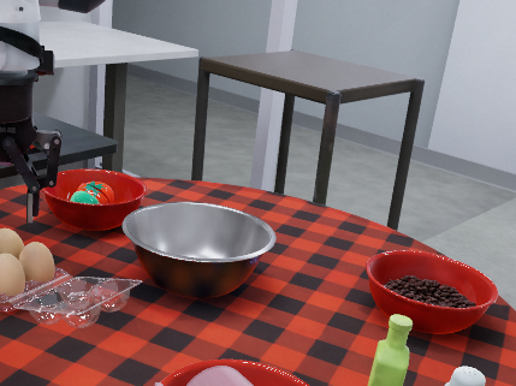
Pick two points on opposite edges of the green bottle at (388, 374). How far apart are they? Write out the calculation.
Real span ≈ 3.1 cm
Edge pixels: (371, 370), (405, 378)
Span in pixels = √((405 - 371)² + (378 - 370)²) = 35 px
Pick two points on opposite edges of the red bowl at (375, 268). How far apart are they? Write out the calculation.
Real span ≈ 14.1 cm
Edge pixels: (368, 278), (487, 307)
Span in pixels = √((487 - 368)² + (307 - 278)²) = 122 px
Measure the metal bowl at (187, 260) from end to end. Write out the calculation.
Real span ≈ 16.6 cm
Edge pixels: (134, 250), (268, 250)
Span in pixels = 268 - 134 = 134 px
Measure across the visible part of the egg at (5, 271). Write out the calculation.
Real span ≈ 4.5 cm
Edge pixels: (5, 254), (5, 293)
Span in pixels = 293 - 254 = 39 px
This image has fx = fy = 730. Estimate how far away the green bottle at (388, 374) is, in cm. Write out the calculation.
Distance from the camera = focal length · real span / span in pixels = 730 · 3.1 / 35 = 64.7 cm
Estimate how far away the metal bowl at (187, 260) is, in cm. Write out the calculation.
Distance from the camera = focal length · real span / span in pixels = 730 · 16.6 / 134 = 90.4 cm
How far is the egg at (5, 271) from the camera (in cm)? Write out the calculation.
Distance from the camera = focal length · real span / span in pixels = 730 · 4.5 / 39 = 84.2 cm
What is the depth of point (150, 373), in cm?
76.5
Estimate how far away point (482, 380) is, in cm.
68.3
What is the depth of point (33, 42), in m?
0.724
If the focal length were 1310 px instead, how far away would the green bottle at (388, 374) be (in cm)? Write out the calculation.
Distance from the camera = focal length · real span / span in pixels = 1310 · 3.1 / 35 = 116.0 cm
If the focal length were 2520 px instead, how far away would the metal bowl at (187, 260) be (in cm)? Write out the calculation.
Distance from the camera = focal length · real span / span in pixels = 2520 · 16.6 / 134 = 312.2 cm
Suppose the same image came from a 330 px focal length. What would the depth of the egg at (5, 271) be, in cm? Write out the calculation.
Distance from the camera = focal length · real span / span in pixels = 330 · 4.5 / 39 = 38.1 cm
